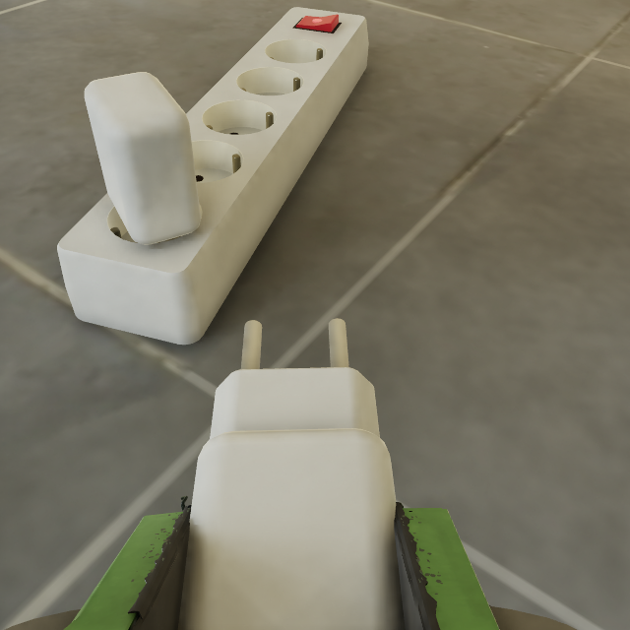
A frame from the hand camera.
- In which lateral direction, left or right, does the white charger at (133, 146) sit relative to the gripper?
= left
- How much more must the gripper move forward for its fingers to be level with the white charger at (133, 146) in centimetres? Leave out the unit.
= 10
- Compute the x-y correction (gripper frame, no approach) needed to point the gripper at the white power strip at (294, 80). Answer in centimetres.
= 1 left and 15 up
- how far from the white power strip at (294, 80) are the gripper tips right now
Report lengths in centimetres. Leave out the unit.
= 29
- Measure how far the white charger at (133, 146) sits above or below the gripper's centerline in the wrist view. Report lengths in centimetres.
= 9 up
